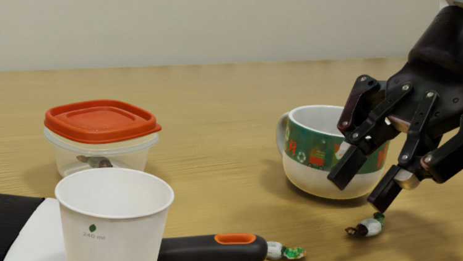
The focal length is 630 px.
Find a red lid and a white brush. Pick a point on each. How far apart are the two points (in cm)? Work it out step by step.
Red lid: at (108, 119), depth ≈ 72.2 cm
White brush: at (23, 234), depth ≈ 56.9 cm
Gap in the image plane ≈ 13.7 cm
Depth gap = 72.2 - 56.9 = 15.3 cm
Straight-line distance = √(gap in the image plane² + depth gap²) = √(13.7² + 15.3²) = 20.5 cm
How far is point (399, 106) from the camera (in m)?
0.543
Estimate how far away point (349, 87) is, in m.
1.243
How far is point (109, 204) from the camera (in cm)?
52.7
